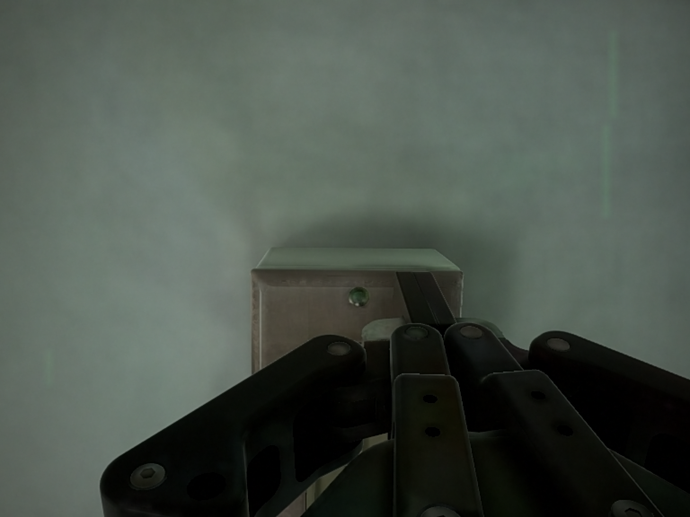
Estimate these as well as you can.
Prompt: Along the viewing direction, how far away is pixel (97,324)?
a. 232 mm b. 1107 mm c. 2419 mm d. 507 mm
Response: a.

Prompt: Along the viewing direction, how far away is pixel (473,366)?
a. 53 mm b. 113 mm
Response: b.

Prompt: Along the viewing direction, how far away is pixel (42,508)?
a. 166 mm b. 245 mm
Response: b.

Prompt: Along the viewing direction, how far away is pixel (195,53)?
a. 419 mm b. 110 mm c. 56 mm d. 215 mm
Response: d.

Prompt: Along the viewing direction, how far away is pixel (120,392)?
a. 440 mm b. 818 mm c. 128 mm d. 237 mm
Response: d.

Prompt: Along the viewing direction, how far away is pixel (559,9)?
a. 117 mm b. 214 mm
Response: b.

